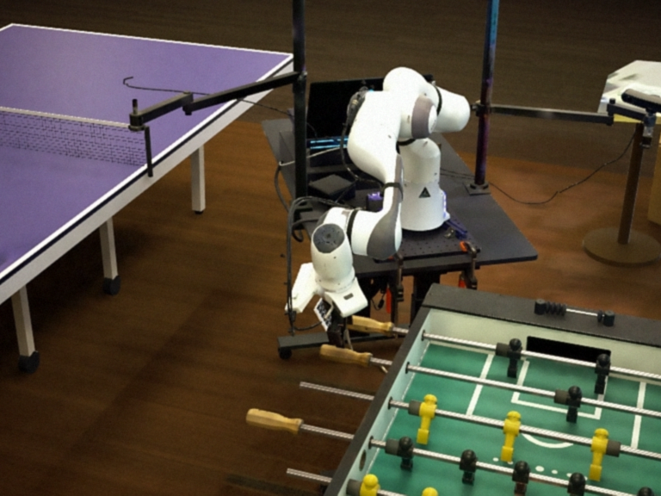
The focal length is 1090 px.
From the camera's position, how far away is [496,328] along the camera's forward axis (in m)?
2.689

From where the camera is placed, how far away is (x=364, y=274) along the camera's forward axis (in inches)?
114.98

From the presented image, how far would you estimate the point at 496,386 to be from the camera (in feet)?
8.108

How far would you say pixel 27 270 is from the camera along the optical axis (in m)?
3.168

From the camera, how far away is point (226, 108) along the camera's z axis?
427.2 cm

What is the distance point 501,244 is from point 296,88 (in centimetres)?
73.0

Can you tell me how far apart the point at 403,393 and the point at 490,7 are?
3.999 ft

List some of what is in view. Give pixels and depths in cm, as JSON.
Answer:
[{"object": "foosball rod", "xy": [515, 348], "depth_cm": 258.1}]

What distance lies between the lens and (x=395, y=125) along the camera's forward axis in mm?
2498

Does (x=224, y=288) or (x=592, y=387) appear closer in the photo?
(x=592, y=387)

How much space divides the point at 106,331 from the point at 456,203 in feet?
5.200

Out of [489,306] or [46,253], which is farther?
[46,253]

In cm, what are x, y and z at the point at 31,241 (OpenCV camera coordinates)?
(-89.7, -1.9, 324.4)

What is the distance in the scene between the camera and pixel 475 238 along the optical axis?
3.102 m

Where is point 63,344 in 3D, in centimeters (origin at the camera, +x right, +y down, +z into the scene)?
(-101.1, 36.3, 409.3)

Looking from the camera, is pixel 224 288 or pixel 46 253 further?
pixel 224 288

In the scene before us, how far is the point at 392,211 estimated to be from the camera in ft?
7.764

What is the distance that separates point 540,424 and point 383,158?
2.294 ft
